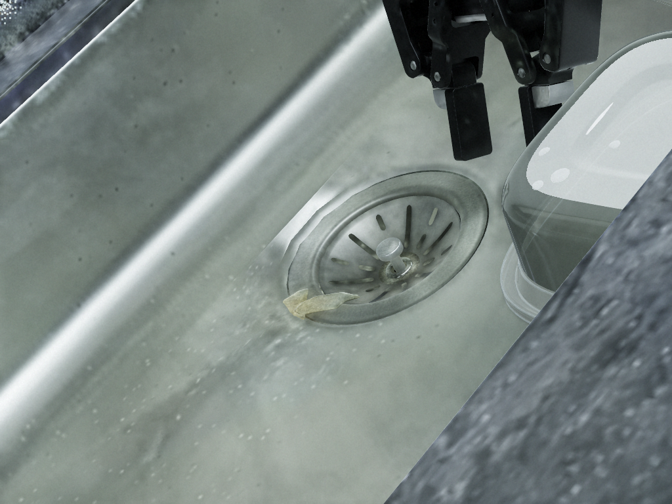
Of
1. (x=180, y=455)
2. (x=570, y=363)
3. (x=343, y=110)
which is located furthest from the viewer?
(x=343, y=110)

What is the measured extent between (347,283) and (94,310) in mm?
140

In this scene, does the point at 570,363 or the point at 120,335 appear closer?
the point at 570,363

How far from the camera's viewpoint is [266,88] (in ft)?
2.906

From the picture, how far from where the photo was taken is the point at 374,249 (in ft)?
2.713

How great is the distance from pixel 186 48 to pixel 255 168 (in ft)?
0.264

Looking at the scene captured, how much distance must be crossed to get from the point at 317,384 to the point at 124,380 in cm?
12.0

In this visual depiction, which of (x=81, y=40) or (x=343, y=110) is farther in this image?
(x=343, y=110)

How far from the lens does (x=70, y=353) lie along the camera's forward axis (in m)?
0.814

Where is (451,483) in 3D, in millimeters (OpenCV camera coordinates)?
(33, 66, 433)

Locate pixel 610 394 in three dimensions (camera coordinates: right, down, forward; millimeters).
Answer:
(78, 41, 431)

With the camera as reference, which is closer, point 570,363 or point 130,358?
point 570,363

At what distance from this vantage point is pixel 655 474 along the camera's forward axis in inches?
15.86

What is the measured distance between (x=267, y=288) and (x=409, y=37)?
0.153m

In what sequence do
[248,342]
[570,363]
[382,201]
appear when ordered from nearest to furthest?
1. [570,363]
2. [248,342]
3. [382,201]

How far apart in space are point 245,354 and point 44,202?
0.137 m

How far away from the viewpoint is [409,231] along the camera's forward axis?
824mm

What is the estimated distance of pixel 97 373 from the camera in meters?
0.805

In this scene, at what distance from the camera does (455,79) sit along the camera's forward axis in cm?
77.2

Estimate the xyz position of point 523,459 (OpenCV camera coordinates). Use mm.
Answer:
(53, 59, 428)

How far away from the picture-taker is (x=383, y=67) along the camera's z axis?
2.974ft

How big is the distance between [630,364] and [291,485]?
27.7cm

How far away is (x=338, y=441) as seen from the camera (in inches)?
27.29
